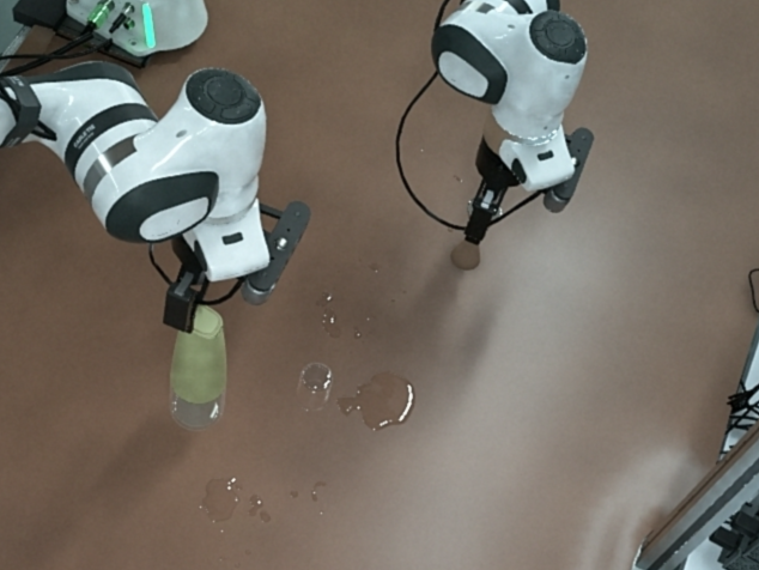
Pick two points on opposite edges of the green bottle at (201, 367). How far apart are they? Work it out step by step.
Physical size: about 6.9 cm
Edges: (171, 367), (225, 367)
Size in the image = 225 - 171 = 54 px
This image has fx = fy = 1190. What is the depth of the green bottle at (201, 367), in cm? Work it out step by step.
Depth = focal length * physical size / size in the image = 1190 * 6.9 / 54 = 152.1 cm
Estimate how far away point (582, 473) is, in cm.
160.4
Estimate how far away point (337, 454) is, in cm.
159.7
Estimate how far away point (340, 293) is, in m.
1.713
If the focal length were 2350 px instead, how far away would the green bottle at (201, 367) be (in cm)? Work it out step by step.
Depth = focal length * physical size / size in the image = 2350 * 6.9 / 54 = 300.3 cm
